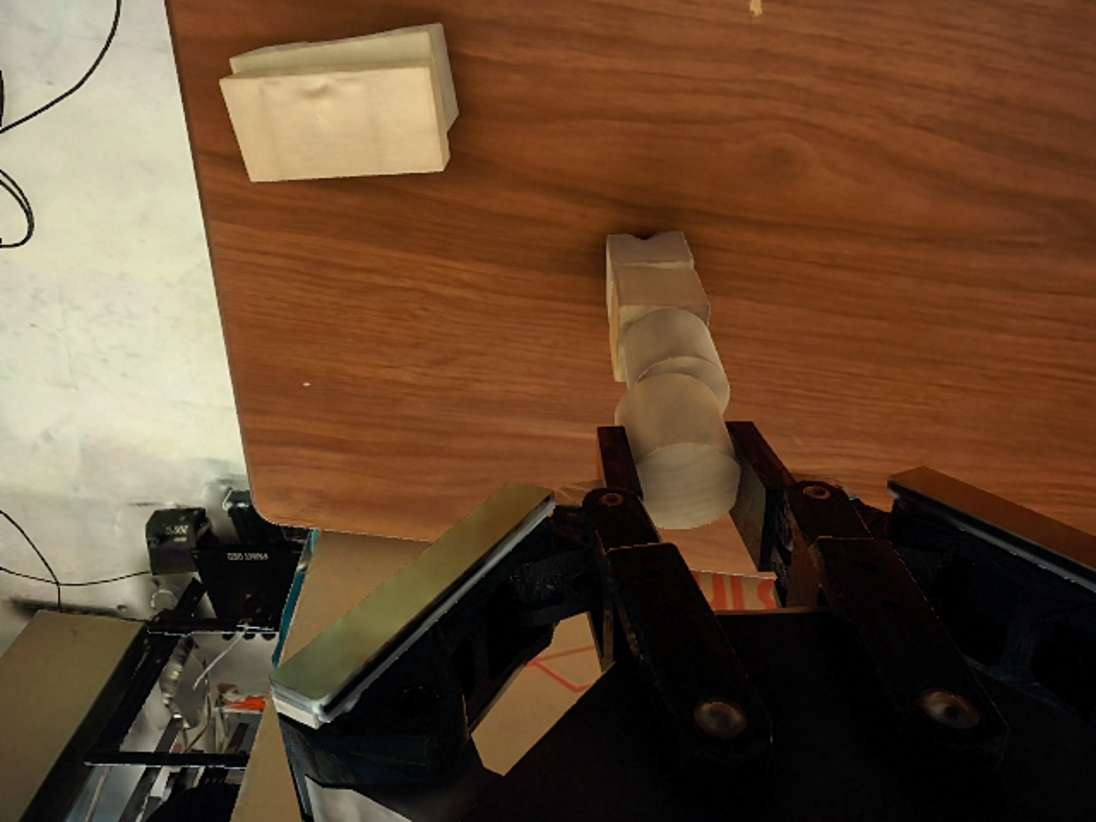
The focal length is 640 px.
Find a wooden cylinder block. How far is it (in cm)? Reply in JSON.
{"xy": [663, 415], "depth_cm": 15.7}
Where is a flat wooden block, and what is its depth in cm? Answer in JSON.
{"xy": [298, 107], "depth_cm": 18.5}
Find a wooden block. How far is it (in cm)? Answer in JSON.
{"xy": [651, 295], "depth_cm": 20.9}
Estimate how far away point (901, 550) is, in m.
0.12
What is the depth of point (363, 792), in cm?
7.9
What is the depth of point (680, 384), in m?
0.17
